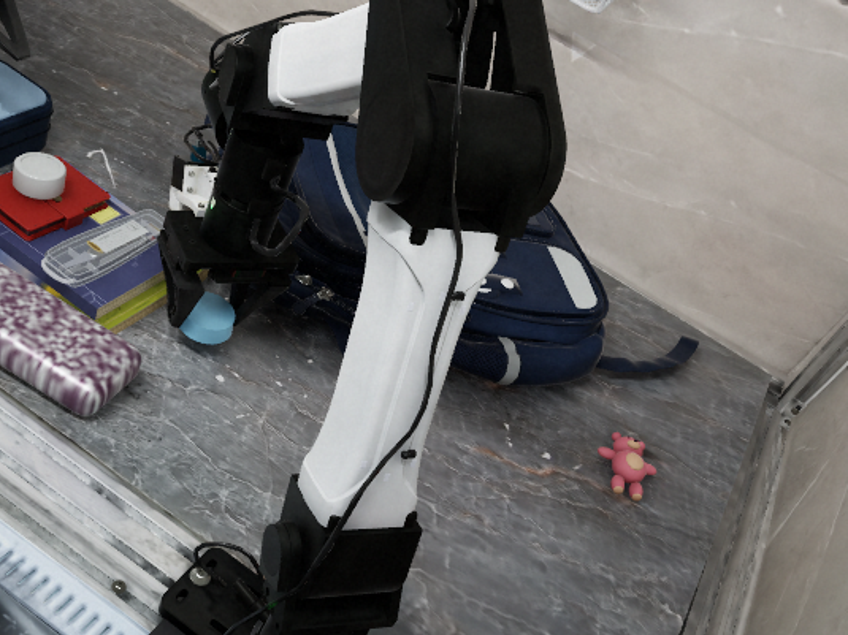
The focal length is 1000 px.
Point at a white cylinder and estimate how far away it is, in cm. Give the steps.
Pixel: (38, 179)
Edges: (13, 175), (66, 175)
Size in the image = 66 - 13 = 53 px
Actual size ≈ 4.6 cm
Distance from the camera = focal length × actual size / size in the image = 1000 × 4.6 / 53 = 86.8 cm
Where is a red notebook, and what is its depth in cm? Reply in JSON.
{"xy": [18, 212], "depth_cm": 89.1}
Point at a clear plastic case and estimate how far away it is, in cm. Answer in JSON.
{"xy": [99, 260], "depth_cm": 87.8}
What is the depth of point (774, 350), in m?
1.25
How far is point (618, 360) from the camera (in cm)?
109.5
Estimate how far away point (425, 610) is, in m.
0.79
